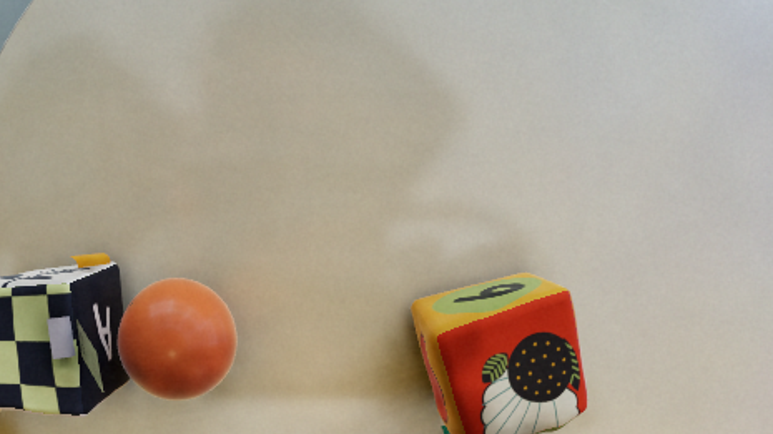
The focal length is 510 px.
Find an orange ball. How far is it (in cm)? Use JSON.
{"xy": [158, 343], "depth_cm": 24.9}
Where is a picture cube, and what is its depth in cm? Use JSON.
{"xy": [487, 358], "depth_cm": 23.9}
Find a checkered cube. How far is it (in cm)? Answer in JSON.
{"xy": [64, 355], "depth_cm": 23.5}
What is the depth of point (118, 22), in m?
0.325
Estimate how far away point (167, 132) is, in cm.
32.4
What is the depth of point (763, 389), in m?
0.322
